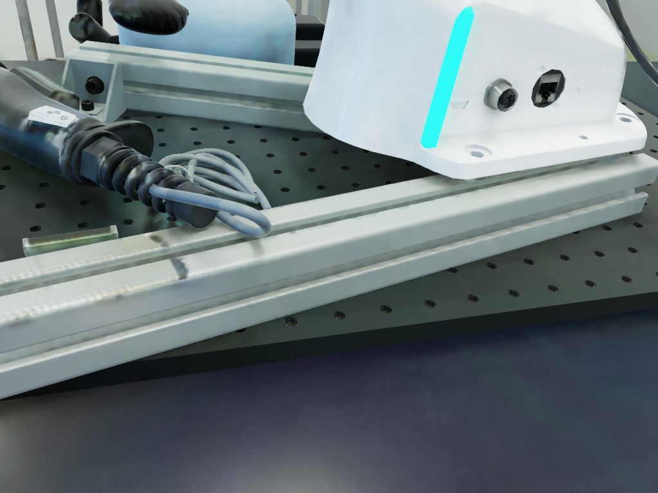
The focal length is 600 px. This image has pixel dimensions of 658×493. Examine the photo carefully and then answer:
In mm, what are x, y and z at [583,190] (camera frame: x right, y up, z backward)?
(155, 34, -366)

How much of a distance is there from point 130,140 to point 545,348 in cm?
25.3

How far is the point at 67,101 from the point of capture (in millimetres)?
376

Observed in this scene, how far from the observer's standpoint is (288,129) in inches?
18.86

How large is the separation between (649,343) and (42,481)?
0.299m

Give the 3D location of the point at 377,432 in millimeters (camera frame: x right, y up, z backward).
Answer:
(21, -80, -259)

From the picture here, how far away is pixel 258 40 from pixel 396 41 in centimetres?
21.1

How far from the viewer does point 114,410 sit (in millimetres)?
256

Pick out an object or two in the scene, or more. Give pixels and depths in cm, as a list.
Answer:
- grey cable [237, 208]: 23.9 cm

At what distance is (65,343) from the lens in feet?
0.828

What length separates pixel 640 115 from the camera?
22.74 inches

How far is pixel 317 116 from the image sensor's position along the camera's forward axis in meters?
0.373

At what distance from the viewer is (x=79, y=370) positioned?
0.825 ft

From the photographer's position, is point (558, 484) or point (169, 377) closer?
point (558, 484)

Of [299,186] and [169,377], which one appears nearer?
[169,377]

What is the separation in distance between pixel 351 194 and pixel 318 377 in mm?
100

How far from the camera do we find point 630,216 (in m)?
0.411

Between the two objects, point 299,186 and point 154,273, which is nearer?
point 154,273
